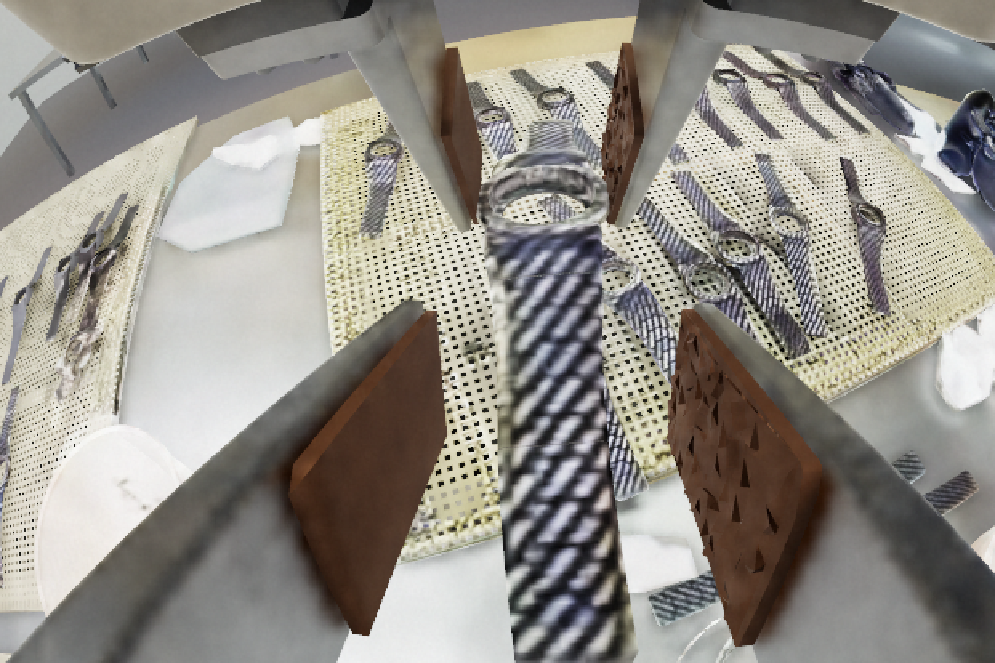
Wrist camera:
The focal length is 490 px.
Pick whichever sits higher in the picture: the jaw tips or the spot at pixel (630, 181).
the spot at pixel (630, 181)
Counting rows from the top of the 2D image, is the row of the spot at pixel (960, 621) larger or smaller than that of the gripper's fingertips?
larger
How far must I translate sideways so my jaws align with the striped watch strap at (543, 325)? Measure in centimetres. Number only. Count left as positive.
0.3
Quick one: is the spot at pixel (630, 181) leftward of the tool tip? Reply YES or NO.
NO
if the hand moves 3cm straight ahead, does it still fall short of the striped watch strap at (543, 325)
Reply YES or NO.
NO
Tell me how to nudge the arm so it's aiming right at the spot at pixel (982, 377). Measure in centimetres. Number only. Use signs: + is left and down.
[-35.0, 9.2]
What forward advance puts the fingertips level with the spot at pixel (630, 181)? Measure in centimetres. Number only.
3.6
